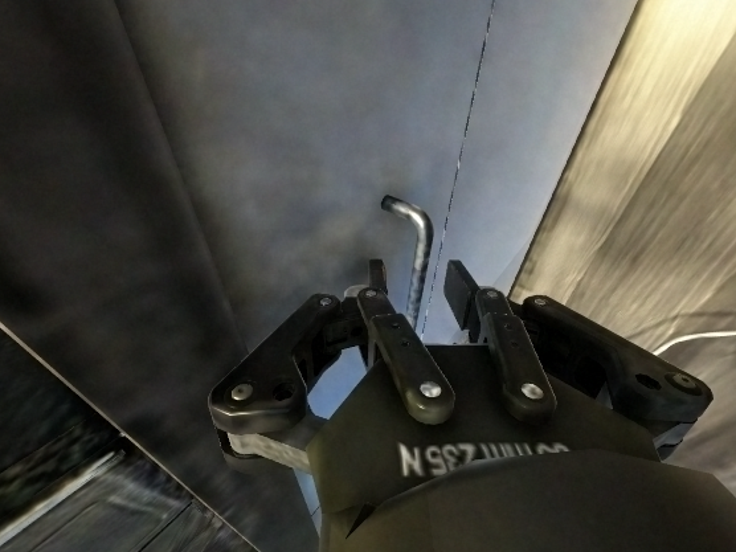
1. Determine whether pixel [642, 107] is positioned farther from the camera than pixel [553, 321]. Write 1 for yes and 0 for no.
1
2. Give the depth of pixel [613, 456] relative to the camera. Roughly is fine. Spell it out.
Four centimetres.
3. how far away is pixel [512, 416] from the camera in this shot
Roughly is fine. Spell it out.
Seven centimetres.
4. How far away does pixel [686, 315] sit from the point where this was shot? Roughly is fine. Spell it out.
Sixty-nine centimetres.
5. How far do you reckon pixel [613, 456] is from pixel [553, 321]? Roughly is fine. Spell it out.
Eight centimetres.
